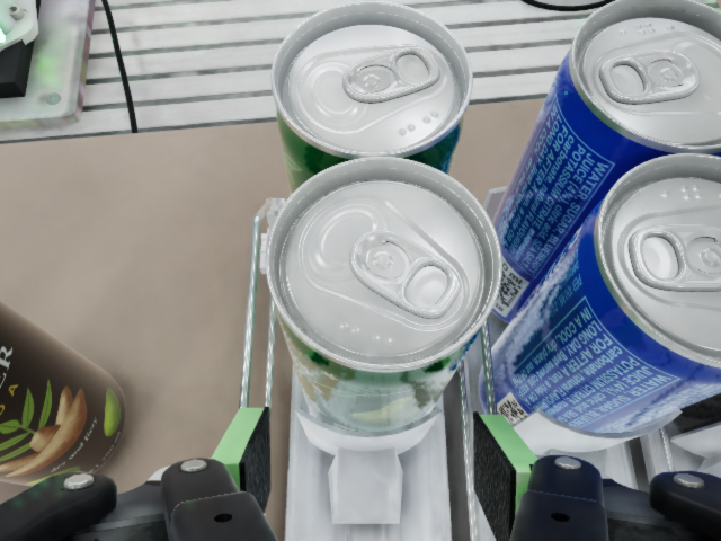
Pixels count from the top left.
distance camera to the spot at (498, 471):
0.123 metres.
nearest to cam (the spot at (607, 96)|the green beverage can at (382, 331)):
The green beverage can at (382, 331).
distance camera to the spot at (704, 165):
0.138 metres.
the spot at (192, 302) distance from viewpoint:
0.274 metres.
